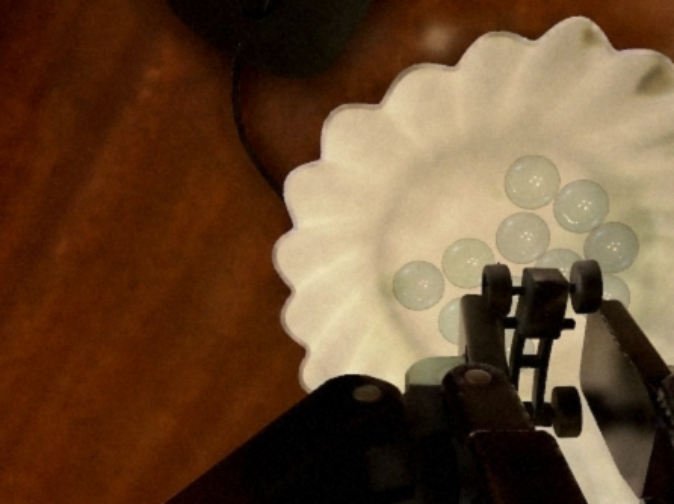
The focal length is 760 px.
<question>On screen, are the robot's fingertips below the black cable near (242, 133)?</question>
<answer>Yes.</answer>
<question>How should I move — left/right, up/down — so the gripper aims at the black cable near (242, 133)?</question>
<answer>The planar move that aligns the end effector with the black cable near (242, 133) is 3.2 in left and 1.2 in up.</answer>
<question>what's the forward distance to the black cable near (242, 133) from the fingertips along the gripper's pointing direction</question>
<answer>For the fingertips to be even with the black cable near (242, 133), the arm must advance 3.4 in.</answer>
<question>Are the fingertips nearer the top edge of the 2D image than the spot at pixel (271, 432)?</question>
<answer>Yes.</answer>
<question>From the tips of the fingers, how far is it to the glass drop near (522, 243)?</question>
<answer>The separation between the fingertips and the glass drop near (522, 243) measures 3.1 in.</answer>
